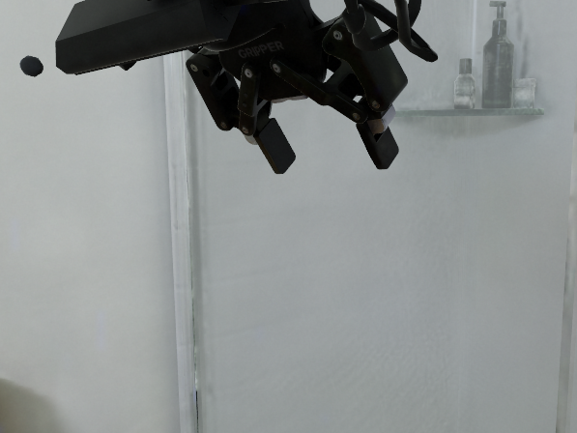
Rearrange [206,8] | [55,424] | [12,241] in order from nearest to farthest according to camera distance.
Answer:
[206,8] → [12,241] → [55,424]

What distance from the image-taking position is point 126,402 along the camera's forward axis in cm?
119.6

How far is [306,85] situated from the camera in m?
0.41

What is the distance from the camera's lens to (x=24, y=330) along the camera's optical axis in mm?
1078

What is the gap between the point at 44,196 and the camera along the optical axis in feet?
3.53

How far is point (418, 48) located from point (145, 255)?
0.98 meters

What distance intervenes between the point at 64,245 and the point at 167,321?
0.792 feet

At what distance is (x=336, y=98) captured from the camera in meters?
0.41

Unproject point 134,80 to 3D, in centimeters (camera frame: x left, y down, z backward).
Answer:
(25.9, -22.8, -114.2)

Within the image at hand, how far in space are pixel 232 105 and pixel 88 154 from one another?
0.68 meters

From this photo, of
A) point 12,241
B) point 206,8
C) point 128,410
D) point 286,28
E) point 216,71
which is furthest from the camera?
point 128,410

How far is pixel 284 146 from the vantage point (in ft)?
1.65

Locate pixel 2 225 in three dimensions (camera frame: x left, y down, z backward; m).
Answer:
(0.442, 0.014, -1.041)

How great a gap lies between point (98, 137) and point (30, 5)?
0.22m

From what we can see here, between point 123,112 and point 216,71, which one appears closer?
point 216,71

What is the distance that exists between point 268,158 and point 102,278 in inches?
28.87

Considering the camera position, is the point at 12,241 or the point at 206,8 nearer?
the point at 206,8

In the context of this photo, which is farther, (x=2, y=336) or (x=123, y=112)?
(x=123, y=112)

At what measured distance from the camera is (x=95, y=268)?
1136 mm

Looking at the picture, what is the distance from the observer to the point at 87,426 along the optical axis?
115.8 cm

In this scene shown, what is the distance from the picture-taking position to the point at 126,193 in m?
1.15

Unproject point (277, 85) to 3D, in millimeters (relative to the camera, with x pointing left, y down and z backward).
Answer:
(7, -84, -434)

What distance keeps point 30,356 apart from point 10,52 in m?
0.48
